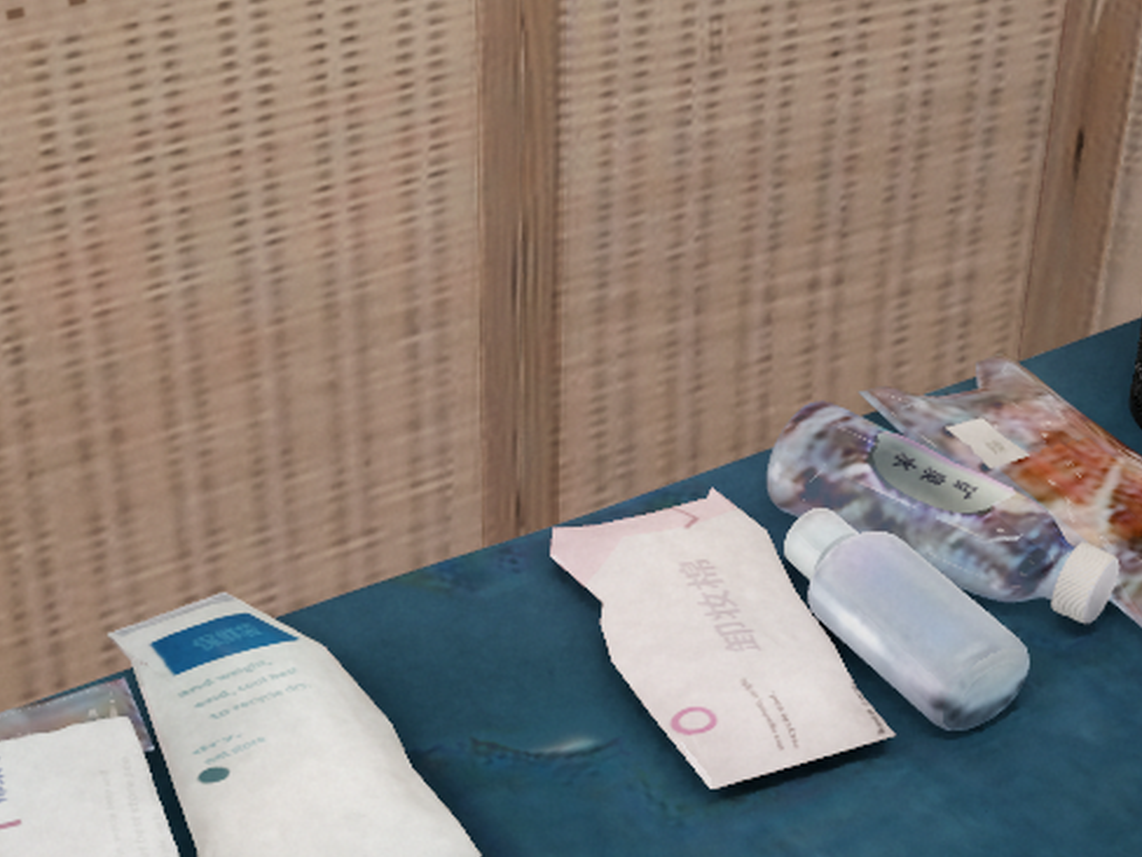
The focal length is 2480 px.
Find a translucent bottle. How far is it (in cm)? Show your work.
Position in the image: (855, 591)
Edges: (830, 549), (1004, 706)
Size in the image = sqrt((1004 - 830)^2 + (706 - 549)^2) = 234 px
Physical size: about 10.0 cm
Depth = focal length * physical size / size in the image = 2480 * 10.0 / 234 = 106.0 cm
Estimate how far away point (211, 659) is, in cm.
101.7
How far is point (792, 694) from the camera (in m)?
1.017
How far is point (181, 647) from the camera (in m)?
1.026
